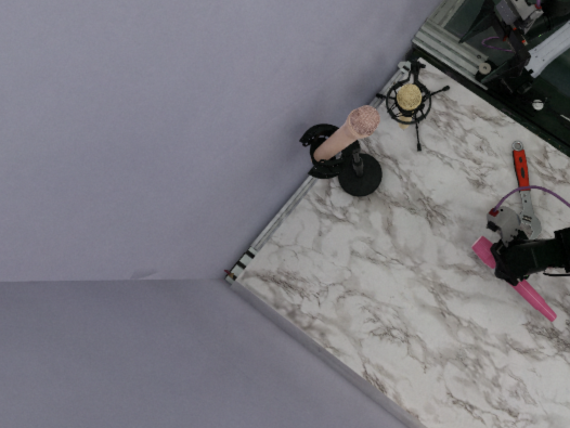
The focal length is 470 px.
Q: How far away does the beige microphone near column 361, row 129 sit from the point where this was shot? Report lengths in inches. Roughly is fine.
A: Around 30 inches
Q: How far away from the viewer does the black holder near column 366, row 176 sit? Report lengths in inches. Roughly is fine.
A: Around 46 inches
Q: What's the 3D distance the black holder near column 366, row 176 to pixel column 119, row 85? Report lengths in inches. Roughly is fine.
A: Around 30 inches
Q: By how much does the camera's distance to pixel column 141, row 285 exceed its distance to pixel column 12, row 398? Report lengths in inches. Roughly is fine.
A: Around 16 inches
